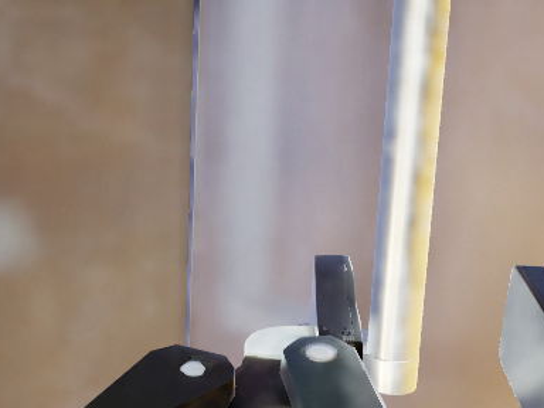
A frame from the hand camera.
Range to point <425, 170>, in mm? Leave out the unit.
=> 193
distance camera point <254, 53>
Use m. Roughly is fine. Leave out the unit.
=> 0.20
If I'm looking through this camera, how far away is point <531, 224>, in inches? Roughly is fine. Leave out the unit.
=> 12
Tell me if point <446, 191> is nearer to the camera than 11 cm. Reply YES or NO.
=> NO
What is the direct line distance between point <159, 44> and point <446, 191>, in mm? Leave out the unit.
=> 112
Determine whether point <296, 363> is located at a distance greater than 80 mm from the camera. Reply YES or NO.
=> YES
